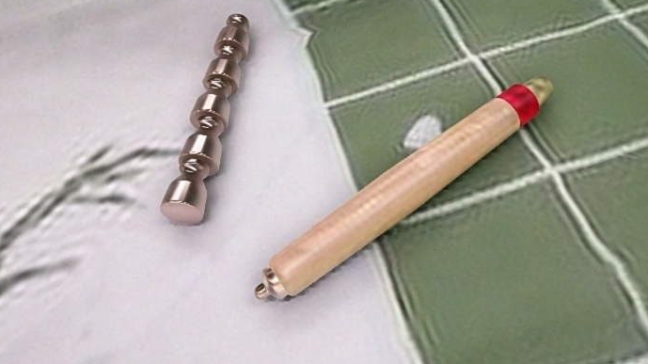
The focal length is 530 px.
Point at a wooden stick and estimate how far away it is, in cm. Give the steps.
Pixel: (485, 123)
Edge pixels: (254, 294), (550, 83)
Size in pixels = √((550 − 254)² + (294 − 83)²) = 364 px
Physical size ≈ 9.5 cm
Depth = focal length × physical size ÷ size in pixels = 530 × 9.5 ÷ 364 = 13.8 cm
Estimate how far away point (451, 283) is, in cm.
12.4
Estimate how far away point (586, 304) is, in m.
0.115
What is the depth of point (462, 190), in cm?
13.9
